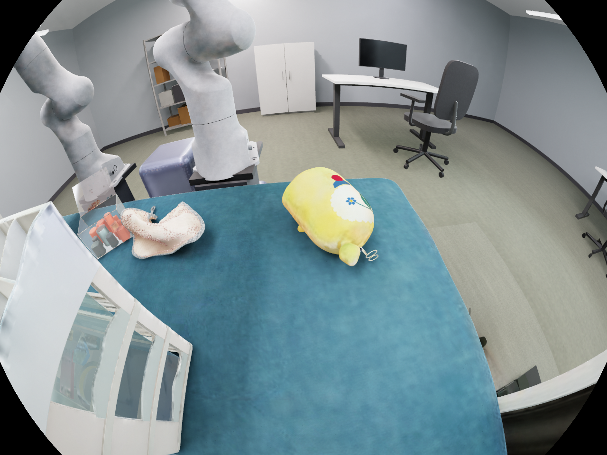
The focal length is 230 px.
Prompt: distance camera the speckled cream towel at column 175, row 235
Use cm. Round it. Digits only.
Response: 32

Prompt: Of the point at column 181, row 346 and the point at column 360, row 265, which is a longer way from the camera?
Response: point at column 360, row 265

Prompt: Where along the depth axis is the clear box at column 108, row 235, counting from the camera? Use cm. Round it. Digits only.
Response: 35

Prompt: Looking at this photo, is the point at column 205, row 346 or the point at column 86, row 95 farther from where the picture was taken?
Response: point at column 86, row 95

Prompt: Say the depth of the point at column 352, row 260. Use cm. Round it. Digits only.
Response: 30

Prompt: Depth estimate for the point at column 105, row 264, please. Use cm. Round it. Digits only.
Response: 34

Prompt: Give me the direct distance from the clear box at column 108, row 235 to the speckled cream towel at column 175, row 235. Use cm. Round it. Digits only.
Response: 20

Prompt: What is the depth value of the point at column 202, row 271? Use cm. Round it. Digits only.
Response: 34

